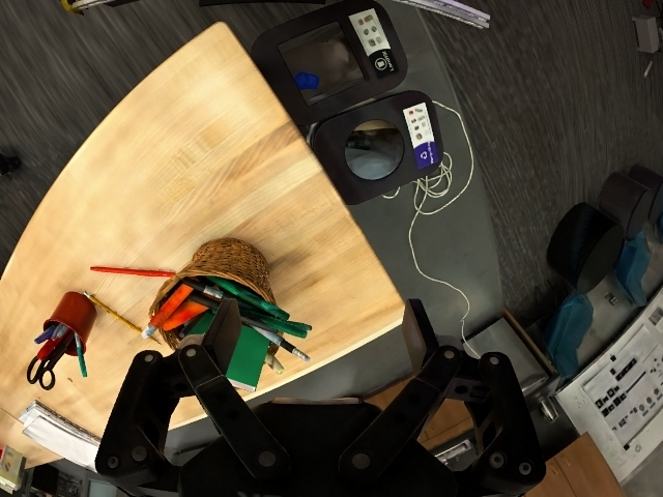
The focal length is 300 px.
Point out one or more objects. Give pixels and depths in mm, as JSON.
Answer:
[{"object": "dark bin lid", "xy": [328, 143], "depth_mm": 815}, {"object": "orange marker", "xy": [165, 309], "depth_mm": 289}, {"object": "red cup", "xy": [78, 319], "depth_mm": 357}, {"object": "brown wicker basket", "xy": [241, 265], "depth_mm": 348}]

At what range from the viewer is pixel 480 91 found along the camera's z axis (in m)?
1.322

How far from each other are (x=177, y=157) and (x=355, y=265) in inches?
12.25

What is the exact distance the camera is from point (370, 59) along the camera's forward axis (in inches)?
27.52

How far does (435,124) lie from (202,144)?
752mm

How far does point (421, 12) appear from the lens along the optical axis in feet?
3.482

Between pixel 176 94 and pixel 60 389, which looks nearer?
pixel 176 94

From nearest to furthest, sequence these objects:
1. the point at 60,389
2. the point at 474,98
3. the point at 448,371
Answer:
the point at 448,371 < the point at 60,389 < the point at 474,98

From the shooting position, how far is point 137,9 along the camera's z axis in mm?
803

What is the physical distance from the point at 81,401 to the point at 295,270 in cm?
75.1

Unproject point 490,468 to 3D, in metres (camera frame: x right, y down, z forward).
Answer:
(0.046, 0.063, 0.061)

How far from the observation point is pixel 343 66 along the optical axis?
2.914 feet

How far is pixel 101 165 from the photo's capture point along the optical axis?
307 millimetres

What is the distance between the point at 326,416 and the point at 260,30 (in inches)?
54.04

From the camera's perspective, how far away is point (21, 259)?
0.328 m

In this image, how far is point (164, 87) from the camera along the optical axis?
28.3 cm

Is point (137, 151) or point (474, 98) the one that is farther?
point (474, 98)

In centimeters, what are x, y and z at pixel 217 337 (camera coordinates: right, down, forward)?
(-4.9, 3.8, 11.8)
